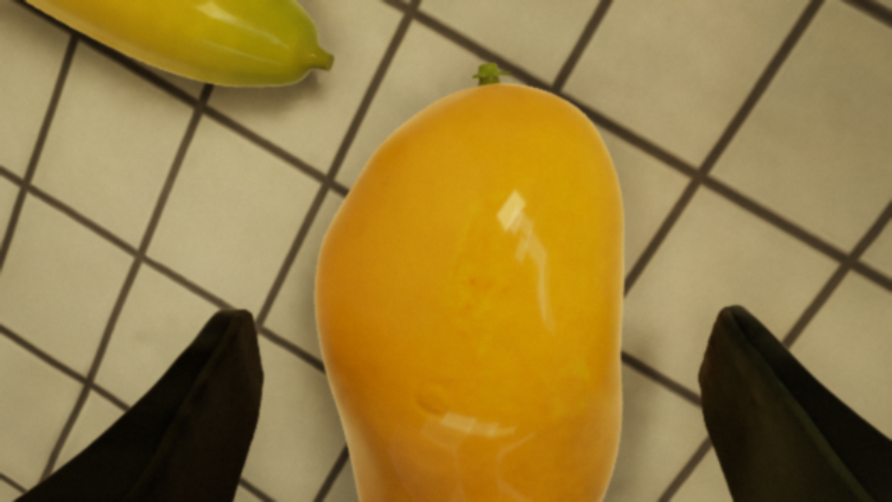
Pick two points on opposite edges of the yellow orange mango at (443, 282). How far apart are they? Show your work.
True span ≈ 6.0 cm
Edge pixels: (314, 282), (624, 282)
Apparent span = 624 − 314 = 310 px
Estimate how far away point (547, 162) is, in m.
0.127
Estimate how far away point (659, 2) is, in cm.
16.1
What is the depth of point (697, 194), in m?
0.169
